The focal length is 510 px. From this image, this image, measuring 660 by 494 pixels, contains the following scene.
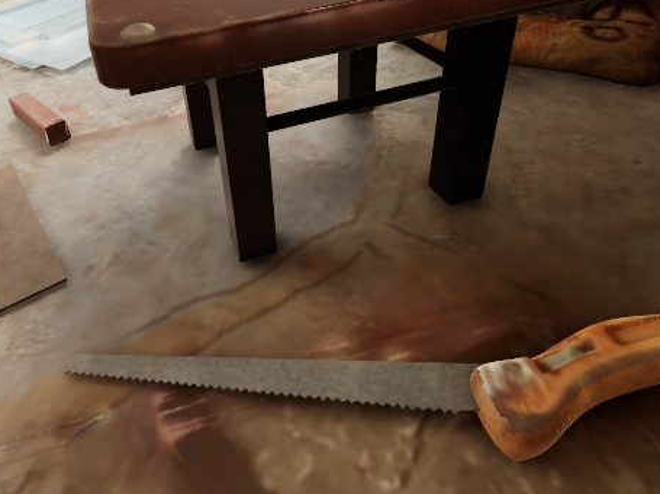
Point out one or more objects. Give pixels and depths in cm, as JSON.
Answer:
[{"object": "brown rectangular plate", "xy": [0, 258], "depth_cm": 35.6}]

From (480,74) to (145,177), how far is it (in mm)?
285

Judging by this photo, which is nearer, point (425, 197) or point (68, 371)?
point (68, 371)

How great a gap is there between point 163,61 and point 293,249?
204mm

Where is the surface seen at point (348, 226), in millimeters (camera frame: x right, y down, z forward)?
(8, -21, 401)

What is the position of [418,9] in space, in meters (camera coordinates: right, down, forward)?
(0.038, -0.112, 0.234)

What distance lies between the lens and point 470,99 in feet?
1.168

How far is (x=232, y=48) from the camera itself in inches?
8.10

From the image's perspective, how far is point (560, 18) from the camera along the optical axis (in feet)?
2.073

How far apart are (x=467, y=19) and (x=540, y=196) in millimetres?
208

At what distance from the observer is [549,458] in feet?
0.951

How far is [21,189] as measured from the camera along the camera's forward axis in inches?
16.49

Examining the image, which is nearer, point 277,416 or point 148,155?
point 277,416

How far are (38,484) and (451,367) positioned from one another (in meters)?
0.220

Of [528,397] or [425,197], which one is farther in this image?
[425,197]

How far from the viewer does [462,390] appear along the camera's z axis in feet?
0.980

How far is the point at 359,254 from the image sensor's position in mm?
380

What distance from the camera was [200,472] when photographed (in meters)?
0.268
